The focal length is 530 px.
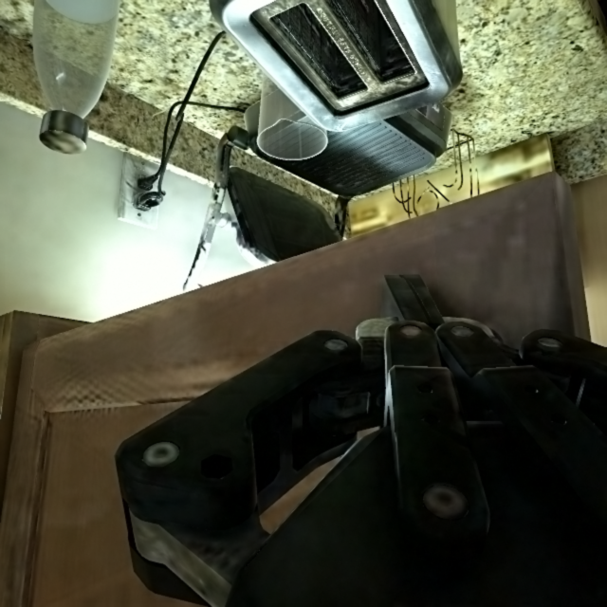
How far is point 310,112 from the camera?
2.047ft

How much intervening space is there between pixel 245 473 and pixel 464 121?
1037mm

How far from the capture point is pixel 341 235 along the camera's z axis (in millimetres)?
1133

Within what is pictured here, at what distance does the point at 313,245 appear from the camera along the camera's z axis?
1002mm

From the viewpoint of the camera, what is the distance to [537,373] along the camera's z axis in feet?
0.329

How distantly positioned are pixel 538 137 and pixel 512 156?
0.186ft

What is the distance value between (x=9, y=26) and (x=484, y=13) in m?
0.671

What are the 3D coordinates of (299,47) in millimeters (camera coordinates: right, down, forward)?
(-4, -269, 559)

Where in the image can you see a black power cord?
(142, 200)

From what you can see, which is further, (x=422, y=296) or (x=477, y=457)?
(x=422, y=296)

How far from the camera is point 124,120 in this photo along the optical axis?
0.889 meters

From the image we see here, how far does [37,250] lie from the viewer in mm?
765

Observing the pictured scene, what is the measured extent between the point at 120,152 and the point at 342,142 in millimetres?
376

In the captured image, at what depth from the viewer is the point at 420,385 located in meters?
0.096

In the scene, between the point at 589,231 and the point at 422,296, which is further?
the point at 589,231

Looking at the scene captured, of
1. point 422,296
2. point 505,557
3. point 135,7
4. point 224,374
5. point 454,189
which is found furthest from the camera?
point 454,189

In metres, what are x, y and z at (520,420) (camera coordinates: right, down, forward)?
(0.036, 0.020, 0.089)

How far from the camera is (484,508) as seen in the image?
0.230ft
